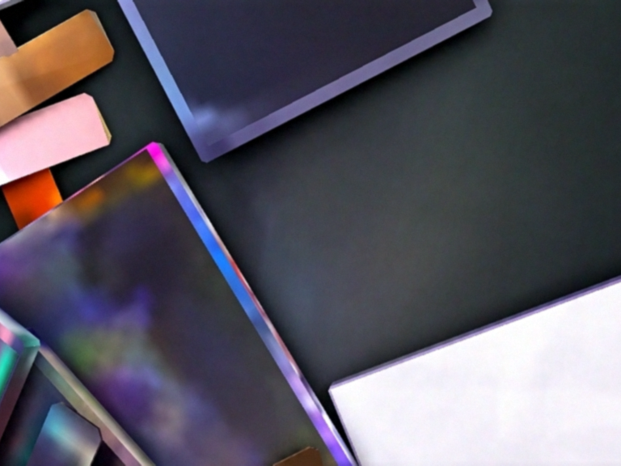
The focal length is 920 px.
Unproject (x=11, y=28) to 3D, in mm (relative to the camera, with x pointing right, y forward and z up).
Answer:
(-35, 108, 24)

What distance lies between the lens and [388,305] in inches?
4.20

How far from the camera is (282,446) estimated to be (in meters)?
0.104

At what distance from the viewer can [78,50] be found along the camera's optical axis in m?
0.105

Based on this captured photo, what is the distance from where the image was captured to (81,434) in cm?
9.1

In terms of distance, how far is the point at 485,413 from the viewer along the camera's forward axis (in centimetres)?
10.3

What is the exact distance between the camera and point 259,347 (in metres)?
0.104

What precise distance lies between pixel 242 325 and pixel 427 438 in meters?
0.025

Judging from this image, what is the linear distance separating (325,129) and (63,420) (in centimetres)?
4.2

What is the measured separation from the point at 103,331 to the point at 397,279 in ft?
0.114

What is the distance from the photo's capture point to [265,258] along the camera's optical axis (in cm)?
10.8

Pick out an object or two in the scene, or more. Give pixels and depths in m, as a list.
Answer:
- loose screen (0, 66): 0.103 m

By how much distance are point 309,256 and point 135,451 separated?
0.029 metres

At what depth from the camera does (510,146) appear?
0.102 metres

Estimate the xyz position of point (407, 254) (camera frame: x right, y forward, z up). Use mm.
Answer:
(11, 105, -2)
